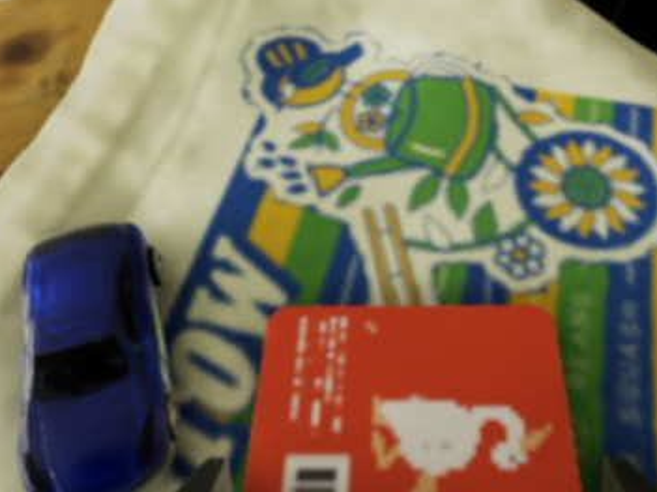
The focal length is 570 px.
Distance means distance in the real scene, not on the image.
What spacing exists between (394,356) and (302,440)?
0.087 ft

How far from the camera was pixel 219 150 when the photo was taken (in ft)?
0.637

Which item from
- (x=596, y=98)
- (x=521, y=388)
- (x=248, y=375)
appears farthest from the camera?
(x=596, y=98)

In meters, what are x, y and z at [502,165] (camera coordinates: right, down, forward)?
(0.057, -0.026, 0.180)

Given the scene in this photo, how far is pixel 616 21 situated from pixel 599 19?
46.7 cm

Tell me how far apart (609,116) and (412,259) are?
0.279 feet

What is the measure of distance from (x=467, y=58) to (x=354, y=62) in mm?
41

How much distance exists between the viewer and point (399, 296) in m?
0.166

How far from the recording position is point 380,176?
0.598ft

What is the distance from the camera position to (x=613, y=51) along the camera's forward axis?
0.639 feet

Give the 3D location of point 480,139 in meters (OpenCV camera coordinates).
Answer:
(0.051, -0.036, 0.184)

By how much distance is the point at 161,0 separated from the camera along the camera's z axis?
211mm

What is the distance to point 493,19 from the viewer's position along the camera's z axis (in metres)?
0.201

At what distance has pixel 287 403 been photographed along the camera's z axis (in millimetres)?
137

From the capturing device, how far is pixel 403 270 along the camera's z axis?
0.169 m

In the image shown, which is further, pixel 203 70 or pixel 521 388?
pixel 203 70

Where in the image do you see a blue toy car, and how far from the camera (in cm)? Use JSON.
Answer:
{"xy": [81, 375], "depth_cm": 14.7}

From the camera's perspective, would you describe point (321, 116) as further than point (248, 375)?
Yes
